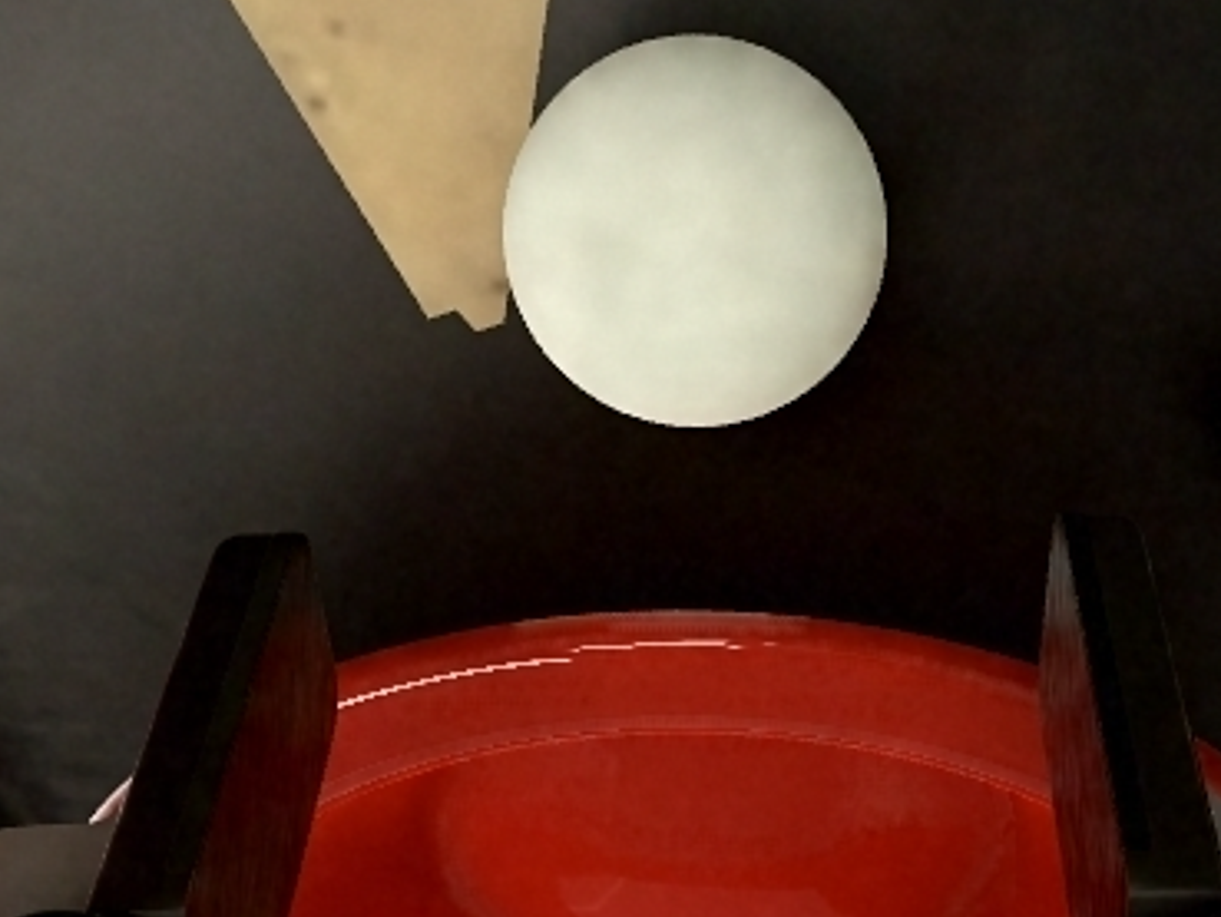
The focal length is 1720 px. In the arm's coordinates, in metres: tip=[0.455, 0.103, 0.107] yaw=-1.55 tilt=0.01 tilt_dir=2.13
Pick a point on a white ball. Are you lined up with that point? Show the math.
White ball: at (679, 283)
Spot straight below the gripper: (698, 366)
Error right in the image ≈ -0.002 m
Error up in the image ≈ 0.009 m
Image right, in the arm's axes = (cos(yaw), sin(yaw)) = (cos(-1.55), sin(-1.55)) = (0.021, -1.000)
Image up, in the arm's axes = (-sin(yaw), cos(yaw)) = (1.000, 0.021)
Move = error right * image right + error up * image up = -0.002 * (0.021, -1.000) + 0.009 * (1.000, 0.021) = (0.009, 0.002) m
Goal = tip + move = (0.455, 0.103) + (0.009, 0.002) = (0.464, 0.105) m
Length of the move = sqrt(0.009^2 + 0.002^2) = 0.009 m
Lined up (within 0.02 m)? 0.009 < 0.02, so yes
